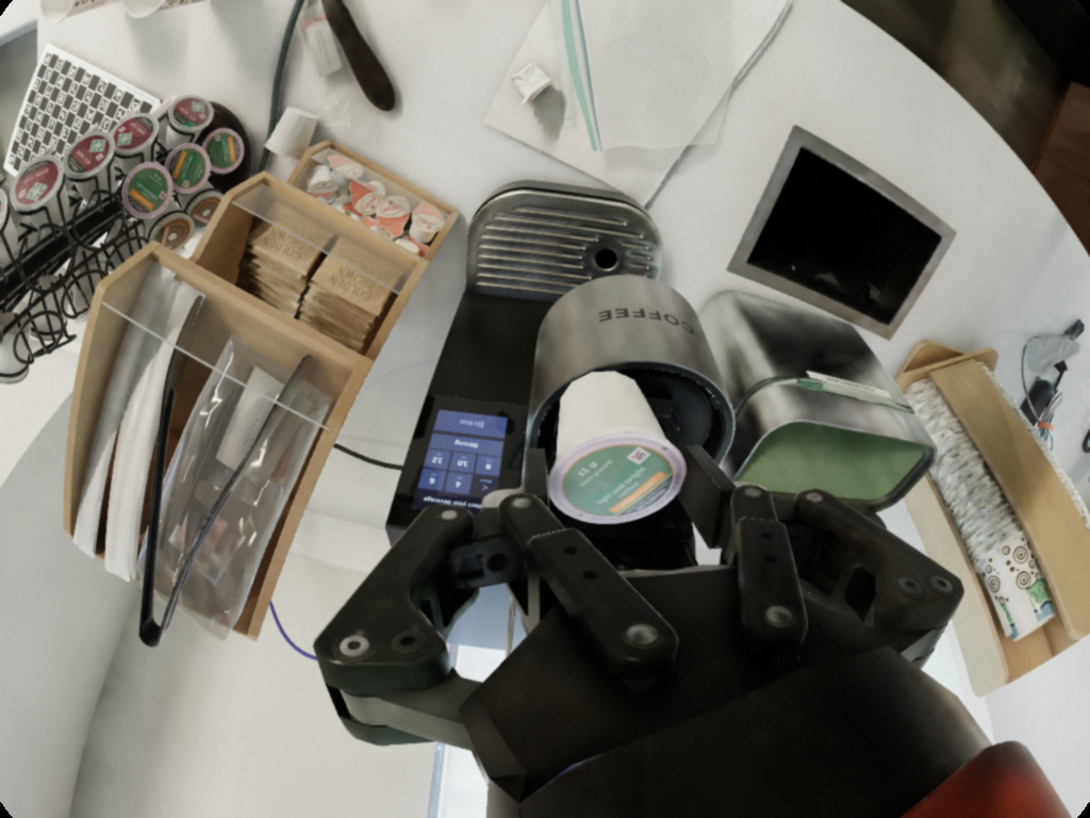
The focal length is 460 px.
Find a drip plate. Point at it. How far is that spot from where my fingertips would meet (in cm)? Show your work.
Where the fingertips would meet: at (613, 468), depth ≈ 16.9 cm
Drip plate: at (579, 244), depth ≈ 43.1 cm
Forward = object depth − fingertip depth = 43.1 − 16.9 = 26.2 cm
Right of the fingertips ≈ 0.8 cm
Down from the fingertips ≈ -18.2 cm
Straight-line distance = √(forward² + right² + down²) = √(26.2² + 0.8² + (-18.2)²) = 31.9 cm
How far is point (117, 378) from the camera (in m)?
0.197
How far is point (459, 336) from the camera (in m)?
0.415
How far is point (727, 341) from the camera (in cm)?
44.4
